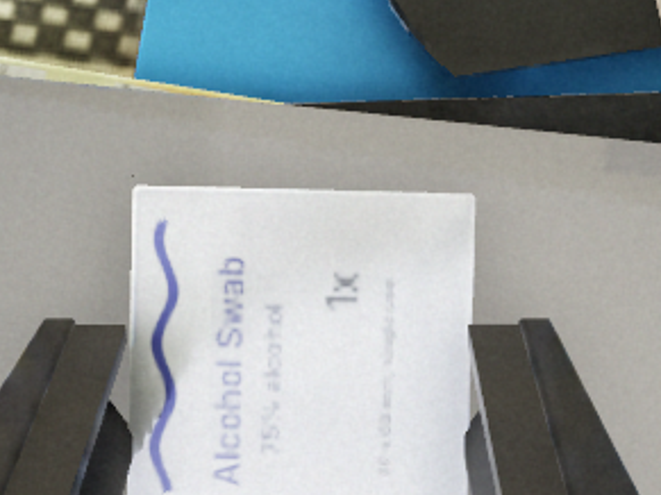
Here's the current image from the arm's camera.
* **point (x=210, y=459) range from camera (millimeters):** 185
* **viewer distance to point (x=96, y=5) (millimeters):** 220
* **the white alcohol swab packet located at (x=287, y=425) ↔ point (x=612, y=14) distance (millimeters):** 91
* **straight-line distance point (x=441, y=482) to point (x=471, y=14) (millimeters):** 80
* **camera range to point (x=403, y=21) (millimeters):** 211
* **point (x=17, y=448) camera range (millimeters):** 150
